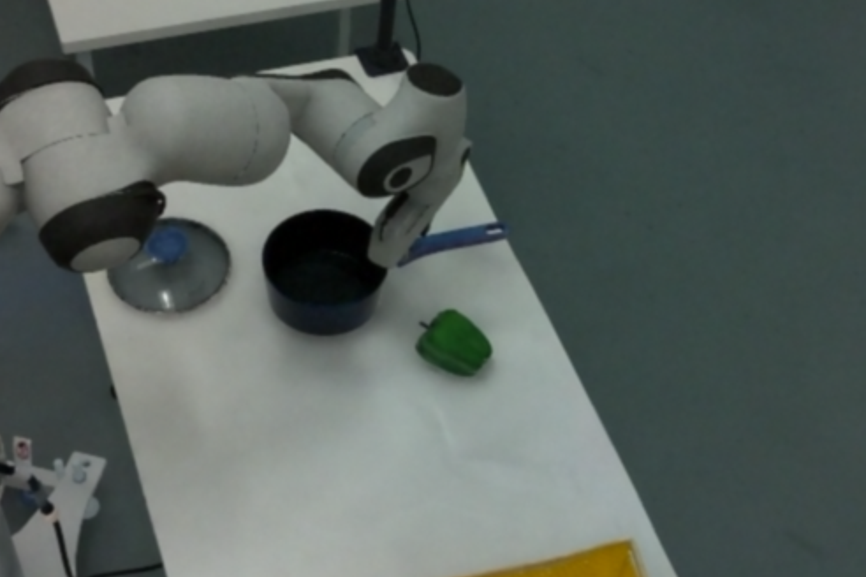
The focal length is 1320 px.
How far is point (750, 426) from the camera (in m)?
2.76
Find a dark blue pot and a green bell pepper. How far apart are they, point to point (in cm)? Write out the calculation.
Dark blue pot: pixel (321, 245), depth ≈ 192.5 cm
Green bell pepper: pixel (444, 342), depth ≈ 178.9 cm
Gap in the image plane ≈ 22.9 cm
Depth gap = 192.5 − 178.9 = 13.6 cm
Total distance = √(gap in the image plane² + depth gap²) = √(22.9² + 13.6²) = 26.6 cm
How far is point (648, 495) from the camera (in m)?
2.62
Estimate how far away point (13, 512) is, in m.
2.41
